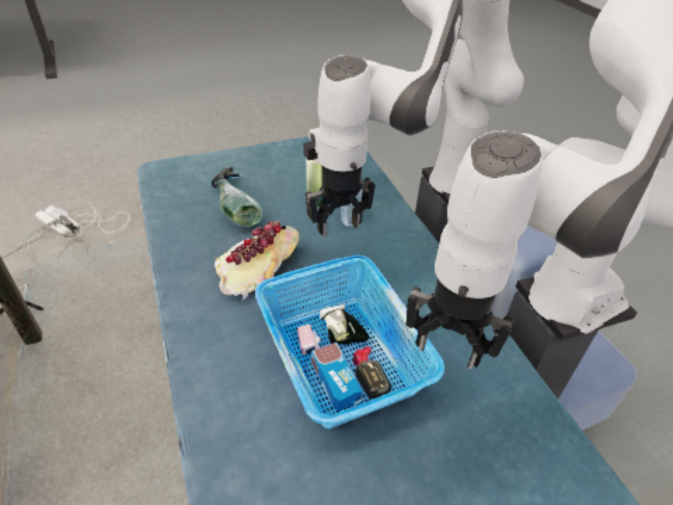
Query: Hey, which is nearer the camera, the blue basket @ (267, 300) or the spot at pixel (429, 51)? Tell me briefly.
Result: The spot at pixel (429, 51) is closer to the camera.
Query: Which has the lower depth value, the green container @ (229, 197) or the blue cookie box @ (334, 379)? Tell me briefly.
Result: That's the blue cookie box.
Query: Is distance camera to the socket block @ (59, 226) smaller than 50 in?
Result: Nope
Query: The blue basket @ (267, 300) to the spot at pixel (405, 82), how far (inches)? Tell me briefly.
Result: About 20.0 in apart.
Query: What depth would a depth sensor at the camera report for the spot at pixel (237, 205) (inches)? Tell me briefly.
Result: That's 51.5 in.
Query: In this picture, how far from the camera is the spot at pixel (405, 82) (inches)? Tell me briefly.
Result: Close to 33.9 in.
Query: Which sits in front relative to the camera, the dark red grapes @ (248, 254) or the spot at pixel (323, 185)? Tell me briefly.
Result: The spot at pixel (323, 185).
